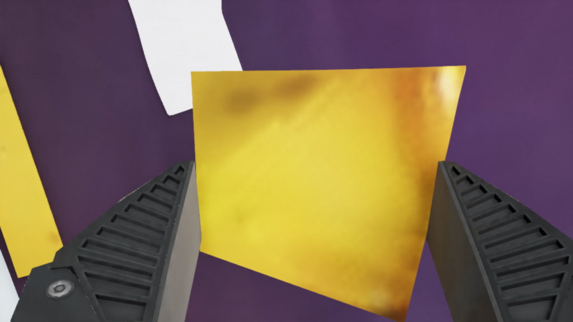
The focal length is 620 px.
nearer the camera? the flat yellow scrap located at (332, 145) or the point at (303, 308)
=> The flat yellow scrap located at (332, 145)
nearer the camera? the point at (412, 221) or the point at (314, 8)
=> The point at (412, 221)
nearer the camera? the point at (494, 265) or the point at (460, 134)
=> The point at (494, 265)
